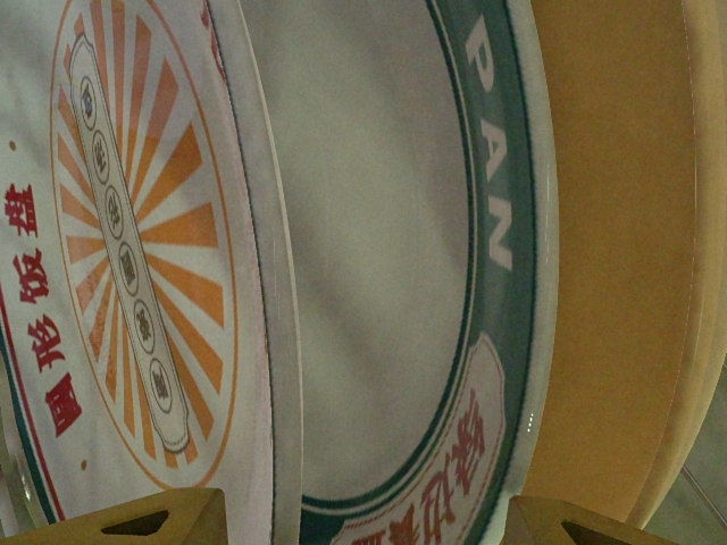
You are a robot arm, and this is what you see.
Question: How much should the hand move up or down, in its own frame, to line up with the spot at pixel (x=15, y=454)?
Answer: It's 1.8 centimeters down.

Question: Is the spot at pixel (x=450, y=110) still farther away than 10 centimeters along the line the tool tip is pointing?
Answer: no

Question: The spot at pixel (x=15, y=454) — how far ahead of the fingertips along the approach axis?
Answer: 3.1 centimeters more.

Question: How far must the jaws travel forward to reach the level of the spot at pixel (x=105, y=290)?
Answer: Approx. 8.4 centimeters.

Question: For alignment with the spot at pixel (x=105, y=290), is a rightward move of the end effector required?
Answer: no

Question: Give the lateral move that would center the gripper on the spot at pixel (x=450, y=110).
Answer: From here, 1.1 centimeters right.

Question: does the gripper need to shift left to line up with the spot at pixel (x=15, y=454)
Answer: yes

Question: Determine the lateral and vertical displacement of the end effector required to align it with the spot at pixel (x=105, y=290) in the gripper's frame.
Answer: It's 6.0 centimeters left and 1.6 centimeters down.

